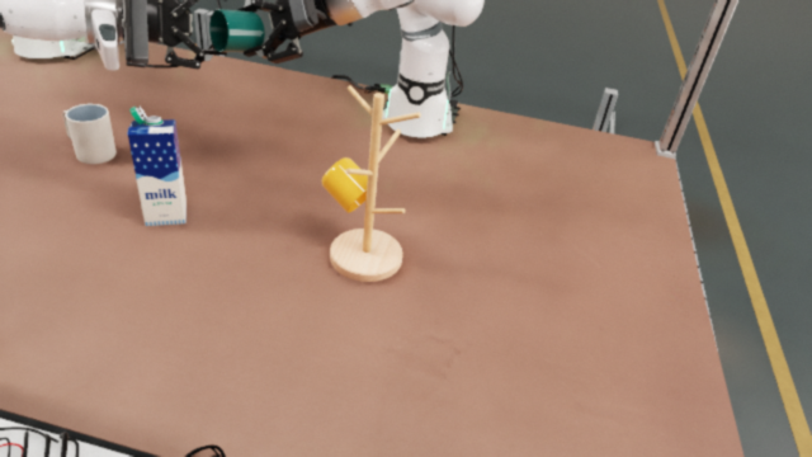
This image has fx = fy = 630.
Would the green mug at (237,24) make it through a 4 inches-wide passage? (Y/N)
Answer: Y
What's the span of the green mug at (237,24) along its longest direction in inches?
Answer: 4.0 inches
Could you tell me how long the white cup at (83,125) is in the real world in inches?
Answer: 5.1 inches
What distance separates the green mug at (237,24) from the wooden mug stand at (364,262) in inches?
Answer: 18.5 inches
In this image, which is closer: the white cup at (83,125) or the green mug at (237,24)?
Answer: the green mug
